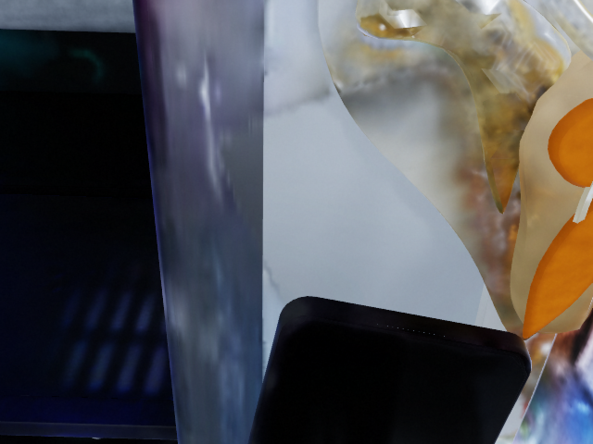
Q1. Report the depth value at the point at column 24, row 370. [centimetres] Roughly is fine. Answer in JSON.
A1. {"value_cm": 41}

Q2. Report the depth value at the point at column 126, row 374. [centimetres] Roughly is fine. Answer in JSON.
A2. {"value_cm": 41}

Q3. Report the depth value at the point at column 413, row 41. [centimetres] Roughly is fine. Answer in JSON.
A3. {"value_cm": 17}

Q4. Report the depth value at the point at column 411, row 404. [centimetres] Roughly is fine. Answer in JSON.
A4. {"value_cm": 17}

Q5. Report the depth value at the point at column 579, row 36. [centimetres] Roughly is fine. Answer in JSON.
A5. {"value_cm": 14}

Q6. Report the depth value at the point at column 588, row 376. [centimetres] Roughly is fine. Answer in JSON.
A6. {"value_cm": 21}

